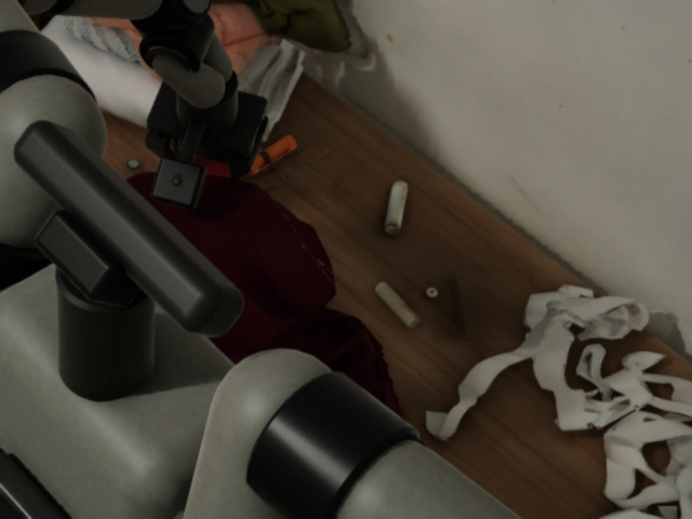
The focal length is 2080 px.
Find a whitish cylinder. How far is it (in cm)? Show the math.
Pixel: (397, 308)
Edge pixels: (378, 284), (416, 325)
Apparent size = √((416 - 378)² + (325 - 284)²) = 56 px
Real size ≈ 5.4 cm
Depth = focal length × real size / apparent size = 2080 × 5.4 / 56 = 200.6 cm
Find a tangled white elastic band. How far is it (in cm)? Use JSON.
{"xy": [559, 308], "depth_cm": 195.5}
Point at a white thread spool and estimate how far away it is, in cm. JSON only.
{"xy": [394, 214], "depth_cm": 202.8}
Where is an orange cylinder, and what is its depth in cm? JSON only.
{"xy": [284, 144], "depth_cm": 207.5}
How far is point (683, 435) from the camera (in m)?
1.882
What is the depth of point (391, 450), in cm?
117.1
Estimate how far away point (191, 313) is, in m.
1.176
